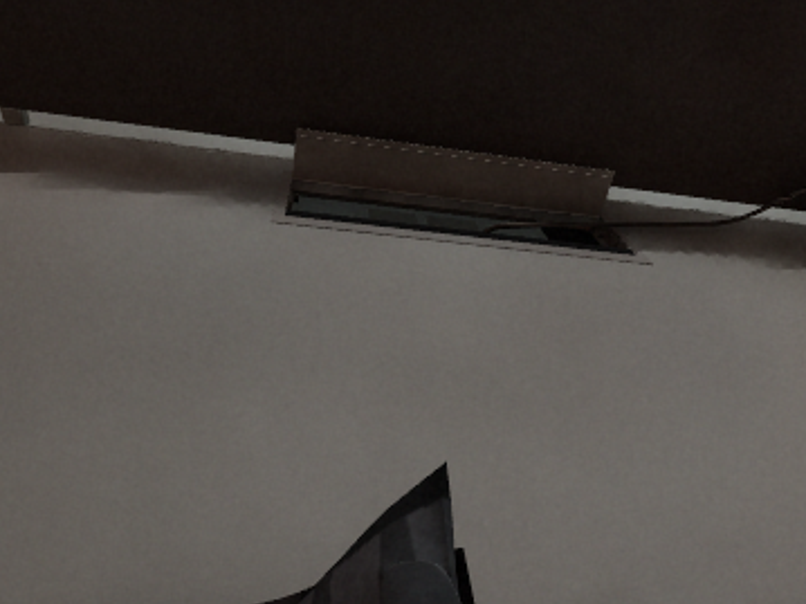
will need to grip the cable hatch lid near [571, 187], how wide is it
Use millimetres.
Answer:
~64 mm
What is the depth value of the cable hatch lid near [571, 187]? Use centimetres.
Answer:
~54.6 cm
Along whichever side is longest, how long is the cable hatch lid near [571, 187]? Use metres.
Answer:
~0.369 m
